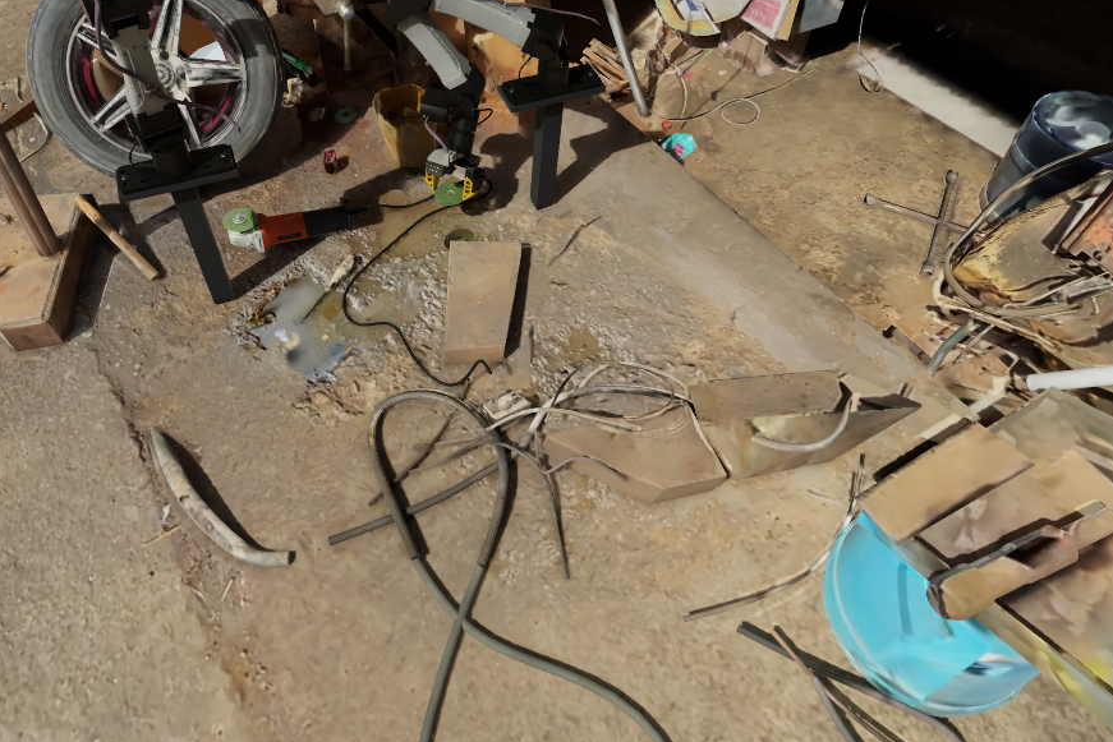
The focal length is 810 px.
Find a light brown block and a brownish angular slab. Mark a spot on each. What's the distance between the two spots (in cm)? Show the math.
Light brown block: at (472, 280), depth ~ 172.3 cm
Brownish angular slab: at (799, 405), depth ~ 142.1 cm
Gap across the image ~ 62.0 cm
Depth gap = 172.3 - 142.1 = 30.2 cm
Straight-line distance = sqrt(gap across the image**2 + depth gap**2) = sqrt(62.0**2 + 30.2**2) = 69.0 cm
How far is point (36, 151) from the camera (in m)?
2.05
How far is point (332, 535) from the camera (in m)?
1.40
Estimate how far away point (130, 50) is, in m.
1.24
